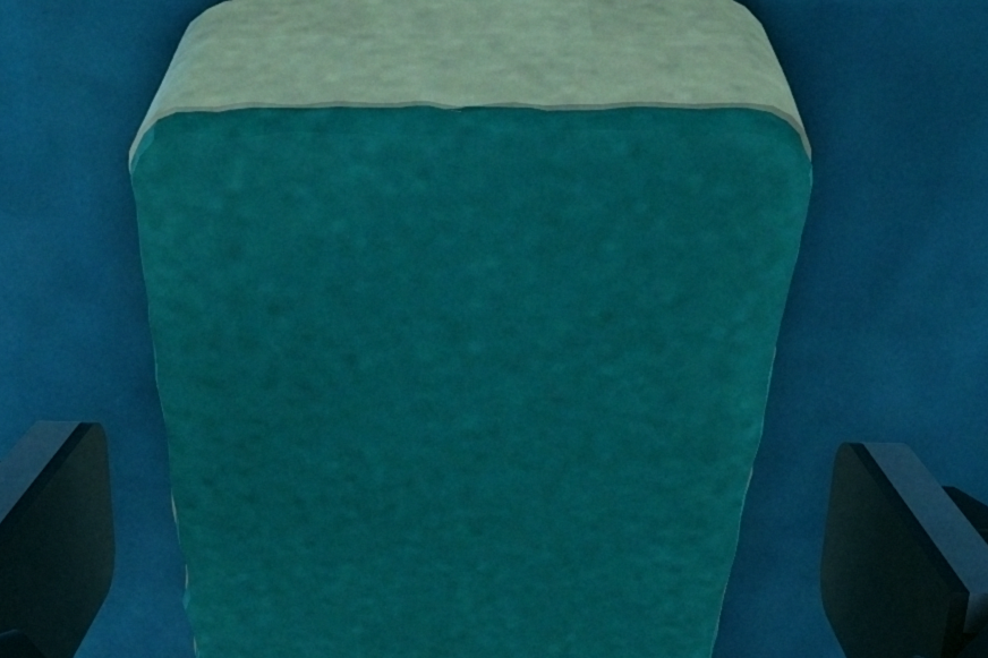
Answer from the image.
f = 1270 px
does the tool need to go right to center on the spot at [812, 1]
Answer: yes
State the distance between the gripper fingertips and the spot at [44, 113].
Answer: 6.8 cm away.
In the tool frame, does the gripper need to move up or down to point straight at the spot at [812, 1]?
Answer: It's up.
